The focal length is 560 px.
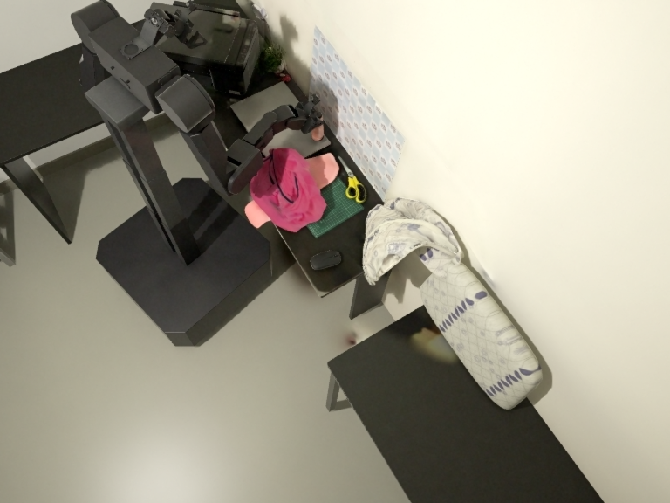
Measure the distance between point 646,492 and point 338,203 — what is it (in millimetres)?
1308

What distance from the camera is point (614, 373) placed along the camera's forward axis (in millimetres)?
1416

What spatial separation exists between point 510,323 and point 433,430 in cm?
42.6

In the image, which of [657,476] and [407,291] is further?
[407,291]

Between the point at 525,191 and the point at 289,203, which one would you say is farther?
the point at 289,203

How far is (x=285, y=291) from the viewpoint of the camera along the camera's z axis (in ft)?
9.017

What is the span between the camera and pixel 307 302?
2728mm

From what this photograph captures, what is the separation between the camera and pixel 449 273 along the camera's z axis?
174.9 cm

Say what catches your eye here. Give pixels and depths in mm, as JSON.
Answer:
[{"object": "yellow handled scissors", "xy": [352, 182], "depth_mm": 2143}, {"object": "green cutting mat", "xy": [338, 214], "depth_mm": 2094}, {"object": "pink garment", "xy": [286, 198], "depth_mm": 2074}, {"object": "small green plant", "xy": [276, 61], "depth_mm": 2297}, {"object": "black computer mouse", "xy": [320, 259], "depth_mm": 1989}]

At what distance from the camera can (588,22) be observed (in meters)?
0.996

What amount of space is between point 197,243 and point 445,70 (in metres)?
1.501

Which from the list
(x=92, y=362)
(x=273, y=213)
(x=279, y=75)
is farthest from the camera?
(x=92, y=362)

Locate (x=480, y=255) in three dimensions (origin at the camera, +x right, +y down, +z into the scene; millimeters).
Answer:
(441, 12, 1715)

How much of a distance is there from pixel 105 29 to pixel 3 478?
1.886 meters

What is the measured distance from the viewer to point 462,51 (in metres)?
1.346

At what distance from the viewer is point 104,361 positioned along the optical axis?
2.568m

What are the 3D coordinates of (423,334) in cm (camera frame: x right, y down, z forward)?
(30.0, 28.0, 191.4)

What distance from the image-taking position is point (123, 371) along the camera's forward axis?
2552 mm
